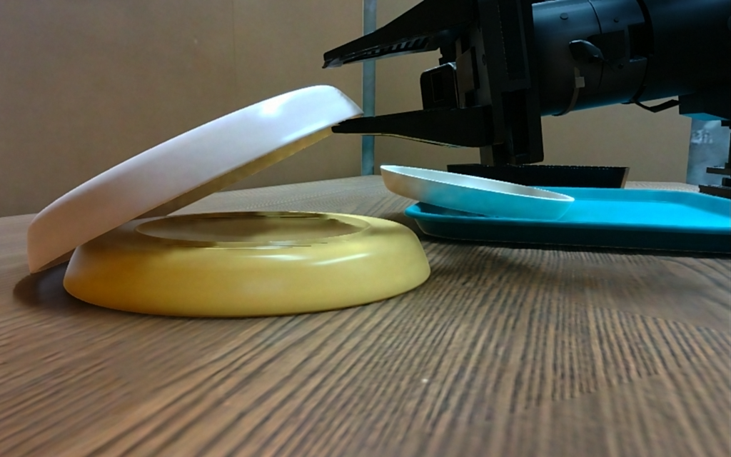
Input: I wonder if the yellow plate @ (197, 255) is further away from the camera than pixel (501, 182).
Output: No.
Input: Estimate the camera's range to the pale pink plate @ (283, 130).
Output: 215 millimeters.
Input: I'm trying to tell which is farther from the camera, pixel (276, 248) or pixel (482, 270).
Output: Pixel (482, 270).
Input: What's the camera's distance to pixel (696, 382)?
Output: 147 millimeters.
Input: Can you tell how far pixel (320, 280) is from the camera?
Output: 209 millimeters.
